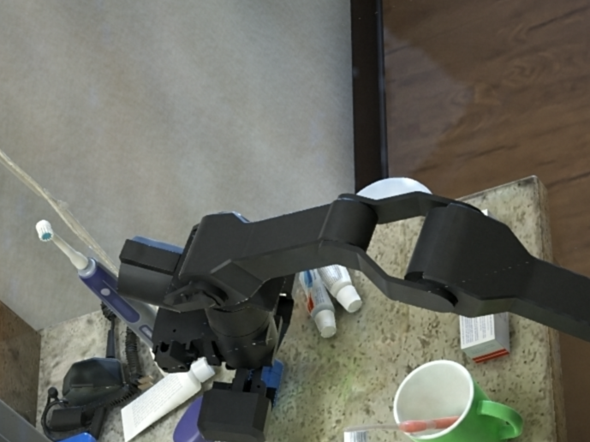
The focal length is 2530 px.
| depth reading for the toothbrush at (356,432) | 7.0 ft |
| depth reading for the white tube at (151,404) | 8.0 ft |
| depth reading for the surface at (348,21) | 12.1 ft |
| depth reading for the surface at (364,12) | 12.4 ft |
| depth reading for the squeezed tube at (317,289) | 7.9 ft |
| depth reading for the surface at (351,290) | 7.8 ft |
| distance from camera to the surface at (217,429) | 7.5 ft |
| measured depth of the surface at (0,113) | 8.8 ft |
